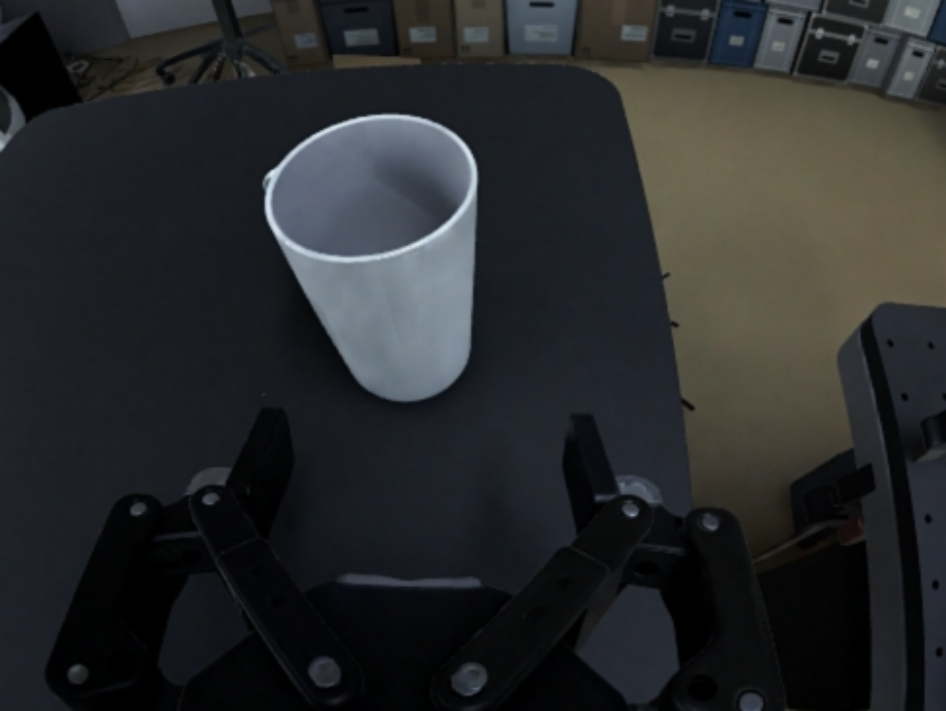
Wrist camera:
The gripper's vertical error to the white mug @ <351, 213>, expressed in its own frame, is 3.2 cm up.
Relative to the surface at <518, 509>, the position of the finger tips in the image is higher.
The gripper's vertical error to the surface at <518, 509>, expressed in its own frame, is 9.1 cm down.
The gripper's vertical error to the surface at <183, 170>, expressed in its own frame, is 2.5 cm up.
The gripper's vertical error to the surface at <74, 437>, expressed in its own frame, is 9.2 cm down.
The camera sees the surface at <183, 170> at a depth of 42.7 cm.
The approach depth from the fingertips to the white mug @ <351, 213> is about 11.5 cm.
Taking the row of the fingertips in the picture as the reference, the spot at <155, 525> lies below it.
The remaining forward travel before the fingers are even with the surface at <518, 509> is 4.1 cm.
